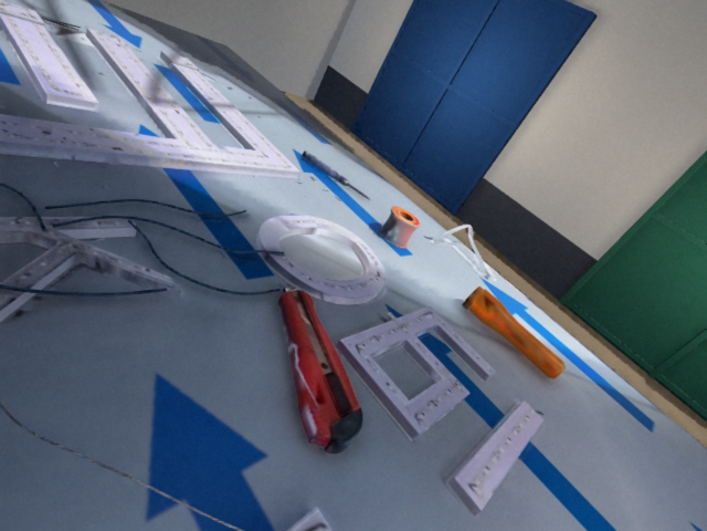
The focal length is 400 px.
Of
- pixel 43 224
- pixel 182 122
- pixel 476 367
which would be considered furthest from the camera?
pixel 182 122

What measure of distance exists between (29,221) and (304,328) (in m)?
0.20

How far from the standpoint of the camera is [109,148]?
37.8 cm

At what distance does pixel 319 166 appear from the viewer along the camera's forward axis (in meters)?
0.63

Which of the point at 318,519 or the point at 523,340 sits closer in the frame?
the point at 318,519

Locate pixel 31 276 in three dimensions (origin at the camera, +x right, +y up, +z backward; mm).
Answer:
(-192, -6, -237)

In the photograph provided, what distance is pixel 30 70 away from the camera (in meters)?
0.44

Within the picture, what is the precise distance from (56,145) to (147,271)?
0.17 meters

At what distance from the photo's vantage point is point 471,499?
262 millimetres

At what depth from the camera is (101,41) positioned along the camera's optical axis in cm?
59.1

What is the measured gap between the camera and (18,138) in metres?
0.33

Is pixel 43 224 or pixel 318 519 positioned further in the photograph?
pixel 43 224

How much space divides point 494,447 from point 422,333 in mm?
123

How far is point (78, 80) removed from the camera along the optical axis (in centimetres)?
46.0

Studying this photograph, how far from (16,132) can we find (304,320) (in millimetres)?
288

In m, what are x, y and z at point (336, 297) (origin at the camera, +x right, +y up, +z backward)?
(-0.016, -0.029, -0.369)

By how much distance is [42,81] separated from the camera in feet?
1.37
